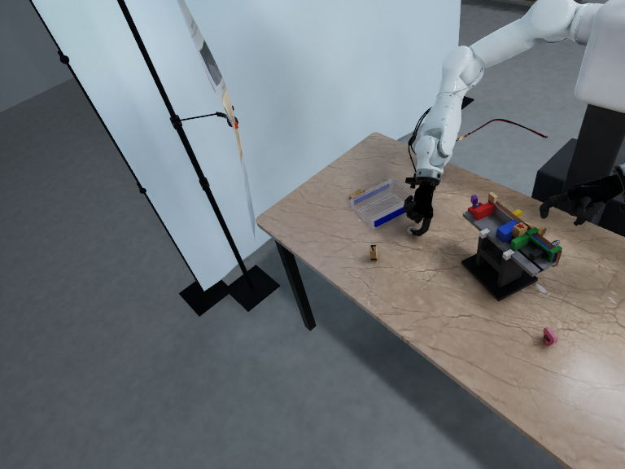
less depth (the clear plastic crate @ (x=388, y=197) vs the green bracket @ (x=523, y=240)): the green bracket
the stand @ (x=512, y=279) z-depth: 1.24 metres
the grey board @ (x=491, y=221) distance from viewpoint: 1.23 metres
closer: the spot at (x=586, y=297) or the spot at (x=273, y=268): the spot at (x=586, y=297)
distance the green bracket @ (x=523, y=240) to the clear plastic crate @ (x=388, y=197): 0.55 metres
